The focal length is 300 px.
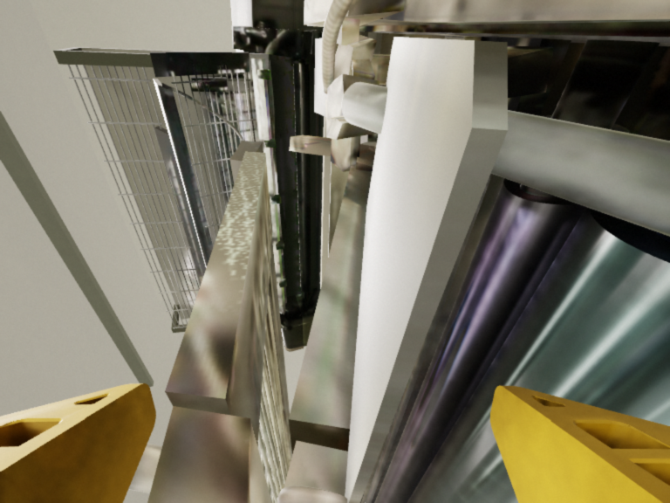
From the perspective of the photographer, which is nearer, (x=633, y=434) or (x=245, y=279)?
(x=633, y=434)

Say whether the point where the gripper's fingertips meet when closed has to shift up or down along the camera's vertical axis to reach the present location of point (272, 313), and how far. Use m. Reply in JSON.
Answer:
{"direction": "down", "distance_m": 0.029}

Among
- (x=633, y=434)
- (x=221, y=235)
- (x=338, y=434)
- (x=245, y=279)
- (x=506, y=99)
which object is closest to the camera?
(x=506, y=99)

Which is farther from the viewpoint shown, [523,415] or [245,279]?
[245,279]

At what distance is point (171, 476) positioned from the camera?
66 mm

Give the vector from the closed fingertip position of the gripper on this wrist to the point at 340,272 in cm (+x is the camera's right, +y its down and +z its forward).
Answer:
(0.6, -3.6, 4.0)

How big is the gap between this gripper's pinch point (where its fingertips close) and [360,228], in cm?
9.2

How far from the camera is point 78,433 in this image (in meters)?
0.060

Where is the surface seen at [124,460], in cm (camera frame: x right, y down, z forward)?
(-5.2, 5.2, 7.4)

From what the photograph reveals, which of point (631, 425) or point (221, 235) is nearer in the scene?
point (631, 425)

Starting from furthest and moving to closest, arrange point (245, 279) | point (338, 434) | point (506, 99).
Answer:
point (245, 279) → point (338, 434) → point (506, 99)

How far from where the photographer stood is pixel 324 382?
0.086 m

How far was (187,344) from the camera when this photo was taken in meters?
0.094

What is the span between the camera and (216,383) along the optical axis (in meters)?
0.084

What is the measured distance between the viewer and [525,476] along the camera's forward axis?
7.0 cm

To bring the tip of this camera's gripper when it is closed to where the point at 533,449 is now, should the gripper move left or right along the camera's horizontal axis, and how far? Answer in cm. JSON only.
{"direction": "right", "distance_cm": 4.9}

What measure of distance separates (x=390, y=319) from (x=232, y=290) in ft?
0.305

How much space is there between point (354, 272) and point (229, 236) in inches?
2.54

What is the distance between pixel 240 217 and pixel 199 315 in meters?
0.069

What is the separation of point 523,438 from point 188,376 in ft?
0.291

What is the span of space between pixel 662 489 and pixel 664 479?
12mm

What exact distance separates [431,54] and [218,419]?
0.285ft

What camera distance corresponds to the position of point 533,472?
0.221 ft

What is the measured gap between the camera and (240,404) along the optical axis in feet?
0.334

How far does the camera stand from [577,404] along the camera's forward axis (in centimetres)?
6.9

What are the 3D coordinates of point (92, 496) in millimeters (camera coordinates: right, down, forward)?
(-52, 52, 64)

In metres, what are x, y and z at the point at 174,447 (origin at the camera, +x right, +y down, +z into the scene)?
(-0.038, 0.046, 0.070)
